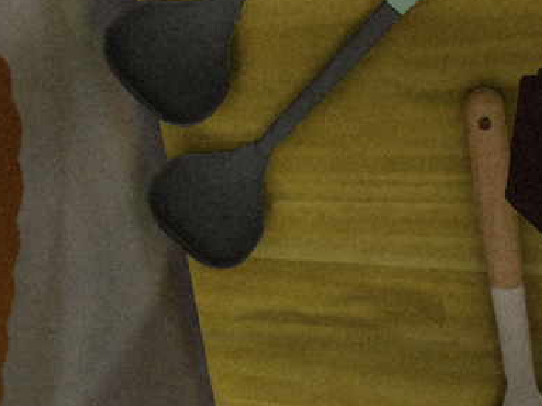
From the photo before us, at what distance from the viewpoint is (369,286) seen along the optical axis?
1.566ft

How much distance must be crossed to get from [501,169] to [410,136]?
58 millimetres

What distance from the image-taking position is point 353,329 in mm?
500

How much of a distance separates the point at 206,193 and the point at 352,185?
0.10 metres

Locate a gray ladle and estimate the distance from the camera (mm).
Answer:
(143, 44), 414 mm

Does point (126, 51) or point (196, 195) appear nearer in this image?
point (126, 51)

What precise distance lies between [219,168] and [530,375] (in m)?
0.24

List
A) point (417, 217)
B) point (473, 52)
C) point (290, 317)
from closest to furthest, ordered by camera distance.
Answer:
point (473, 52) < point (417, 217) < point (290, 317)

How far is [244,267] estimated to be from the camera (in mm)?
501

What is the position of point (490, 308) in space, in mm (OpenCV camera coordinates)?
(146, 70, 457)

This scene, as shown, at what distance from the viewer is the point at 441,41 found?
381 mm

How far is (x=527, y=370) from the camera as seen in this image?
441 mm

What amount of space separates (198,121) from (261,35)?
69mm

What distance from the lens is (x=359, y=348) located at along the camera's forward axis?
0.51m

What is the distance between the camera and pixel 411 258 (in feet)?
1.50

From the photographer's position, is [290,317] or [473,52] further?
[290,317]

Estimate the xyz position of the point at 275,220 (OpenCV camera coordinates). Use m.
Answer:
(0.003, 0.012, 0.473)

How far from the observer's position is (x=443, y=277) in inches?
17.95
